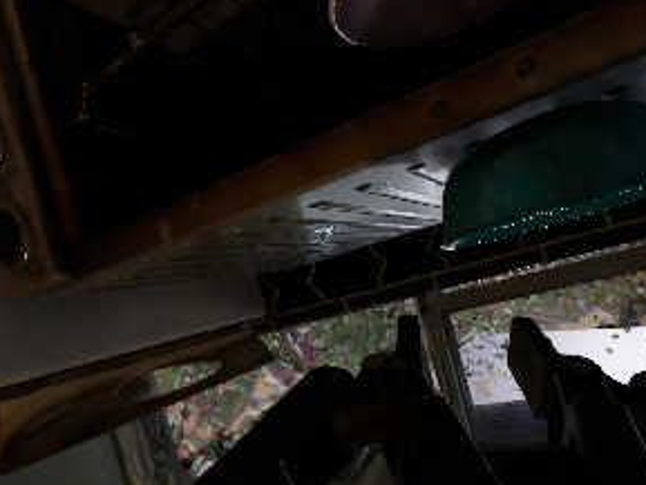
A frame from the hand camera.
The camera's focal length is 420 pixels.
hand lateral shift for the oven wire rack at x=166, y=27: left 142 mm
nearer to end effector the surface at x=217, y=112 vs the surface at x=551, y=229: the surface at x=217, y=112
wrist-cam end effector alignment to the surface at x=633, y=112: right 60 mm, then up 83 mm
approach-axis distance from the fingertips to the oven wire rack at x=166, y=27: 103 mm
jaw tips to the surface at x=633, y=112 forward along the approach axis: 14 mm
